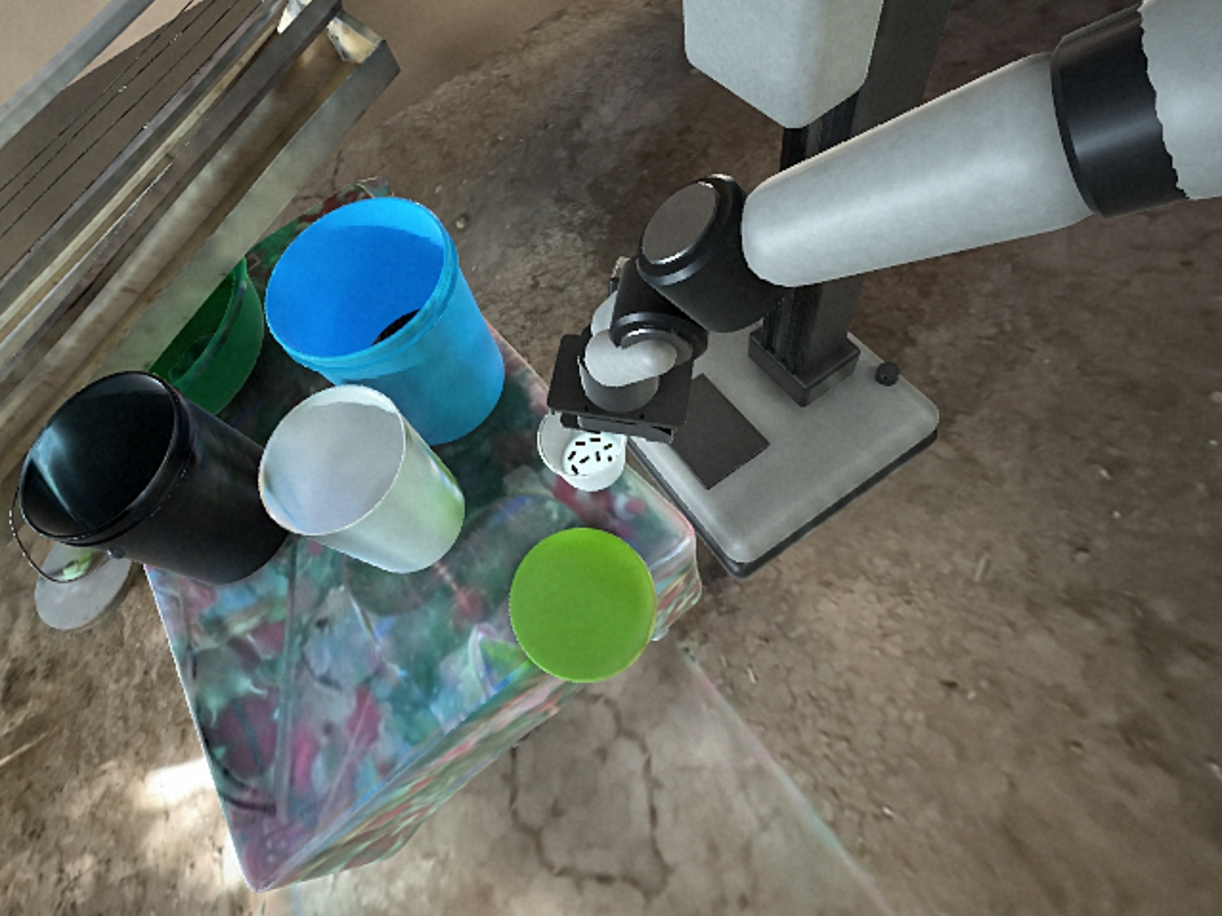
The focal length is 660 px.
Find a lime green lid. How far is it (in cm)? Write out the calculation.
Position in the image: (574, 632)
Edge pixels: (549, 536), (617, 674)
Size in the image = √((617 − 549)² + (674 − 536)²) = 154 px
True size ≈ 13.5 cm
Distance from the camera = focal length × true size / size in the image = 660 × 13.5 / 154 = 57.9 cm
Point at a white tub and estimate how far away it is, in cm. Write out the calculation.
Position in the image: (362, 486)
Edge pixels: (287, 415), (433, 561)
Size in the image = √((433 − 287)² + (561 − 415)²) = 206 px
True size ≈ 19.9 cm
Distance from the camera = focal length × true size / size in the image = 660 × 19.9 / 206 = 63.8 cm
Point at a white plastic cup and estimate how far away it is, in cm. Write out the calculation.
Position in the image: (555, 440)
Edge pixels: (537, 440), (623, 469)
Size in the image = √((623 − 537)² + (469 − 440)²) = 91 px
True size ≈ 8.9 cm
Distance from the camera = focal length × true size / size in the image = 660 × 8.9 / 91 = 64.5 cm
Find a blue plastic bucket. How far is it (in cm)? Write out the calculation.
Position in the image: (444, 396)
Edge pixels: (293, 241), (504, 376)
Size in the image = √((504 − 293)² + (376 − 241)²) = 250 px
True size ≈ 25.5 cm
Distance from the camera = focal length × true size / size in the image = 660 × 25.5 / 250 = 67.3 cm
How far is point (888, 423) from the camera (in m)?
1.19
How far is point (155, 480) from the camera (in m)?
0.56
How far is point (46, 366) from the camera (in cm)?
74.7
